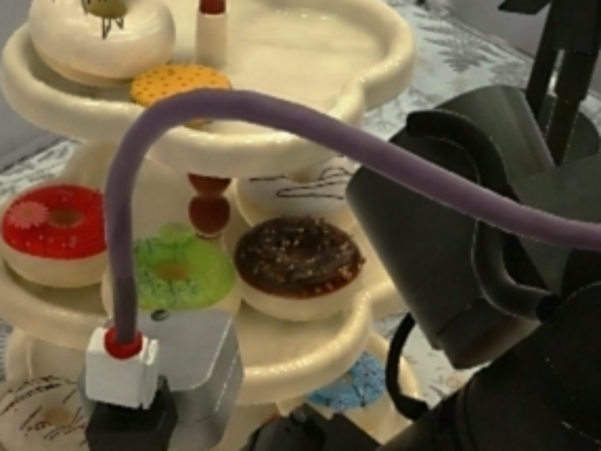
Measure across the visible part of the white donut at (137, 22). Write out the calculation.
True size ≈ 7.0 cm
Edges: (29, 29), (175, 29)
Size in the image = 175 - 29 = 146 px
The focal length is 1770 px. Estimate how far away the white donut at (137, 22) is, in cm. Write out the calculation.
Distance from the camera = focal length * true size / size in the image = 1770 * 7.0 / 146 = 84.9 cm
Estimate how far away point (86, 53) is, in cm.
84.0
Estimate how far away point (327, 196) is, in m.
0.950
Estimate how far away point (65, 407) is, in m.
1.008
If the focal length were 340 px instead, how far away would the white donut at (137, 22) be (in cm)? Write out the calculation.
Distance from the camera = focal length * true size / size in the image = 340 * 7.0 / 146 = 16.3 cm
